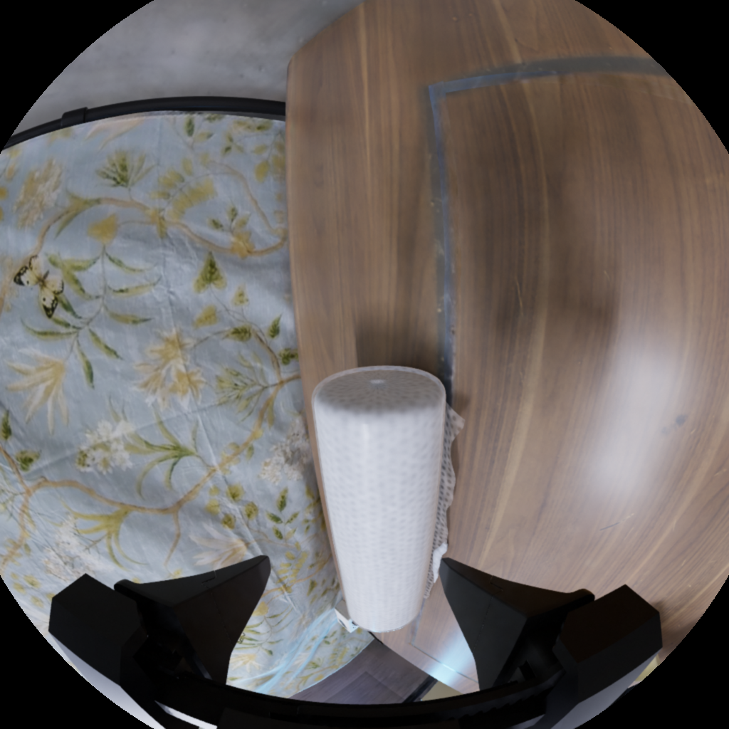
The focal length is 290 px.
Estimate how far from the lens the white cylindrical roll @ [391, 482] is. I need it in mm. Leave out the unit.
218
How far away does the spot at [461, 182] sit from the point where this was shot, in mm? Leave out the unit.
200
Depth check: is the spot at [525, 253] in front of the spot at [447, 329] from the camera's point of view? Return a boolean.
true
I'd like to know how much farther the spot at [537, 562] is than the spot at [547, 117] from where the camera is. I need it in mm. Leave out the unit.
99
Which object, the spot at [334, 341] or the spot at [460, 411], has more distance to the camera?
spot at [334, 341]
